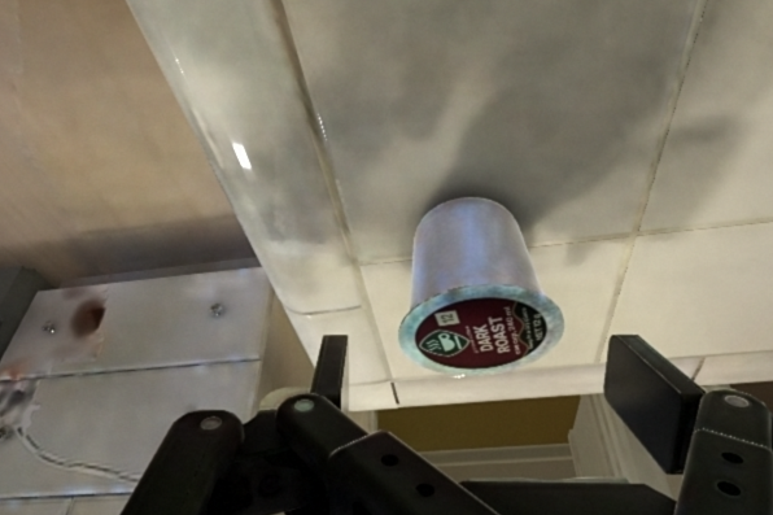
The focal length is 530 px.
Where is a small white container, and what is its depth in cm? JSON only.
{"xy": [455, 251], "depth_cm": 16.2}
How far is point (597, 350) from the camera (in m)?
0.259
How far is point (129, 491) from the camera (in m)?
1.138
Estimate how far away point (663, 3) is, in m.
0.132
